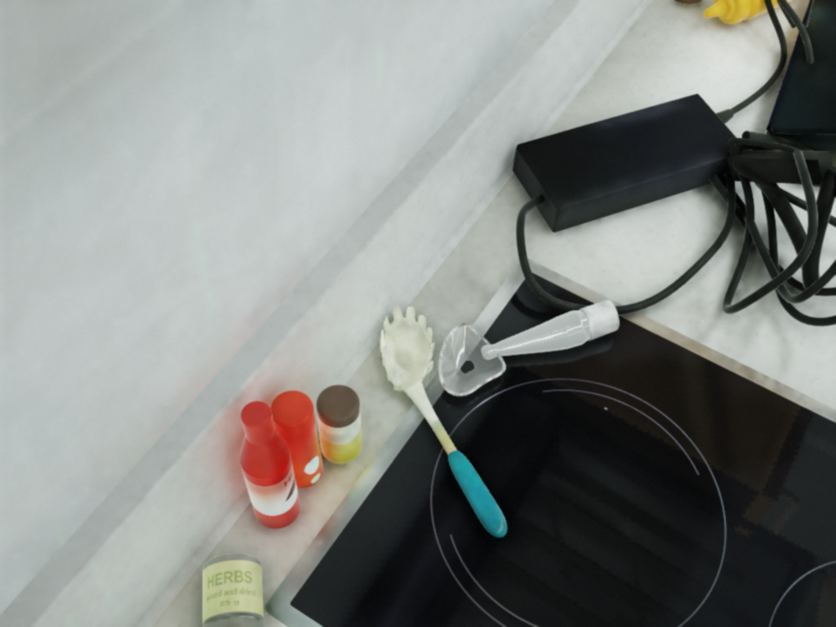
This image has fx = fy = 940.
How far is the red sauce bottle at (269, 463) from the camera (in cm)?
47.9
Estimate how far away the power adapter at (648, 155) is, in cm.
73.5
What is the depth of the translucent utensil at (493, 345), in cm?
63.2
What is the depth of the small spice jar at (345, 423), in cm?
56.0
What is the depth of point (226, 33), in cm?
36.6
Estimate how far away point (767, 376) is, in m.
0.621
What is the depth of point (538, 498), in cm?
56.3
